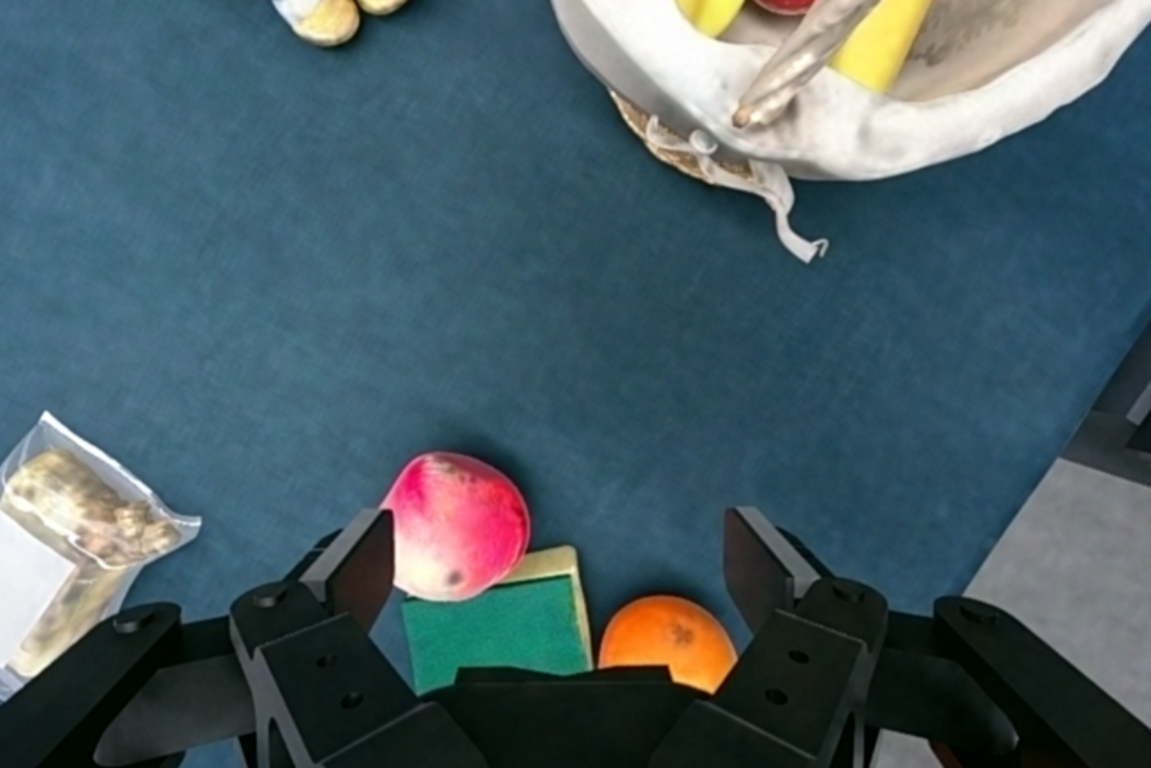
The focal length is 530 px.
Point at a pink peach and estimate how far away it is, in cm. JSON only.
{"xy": [450, 553], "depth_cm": 23.8}
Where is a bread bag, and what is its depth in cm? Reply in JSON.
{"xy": [49, 568], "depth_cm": 27.6}
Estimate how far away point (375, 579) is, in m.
0.123
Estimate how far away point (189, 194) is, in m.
0.307
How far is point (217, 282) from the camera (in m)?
0.309
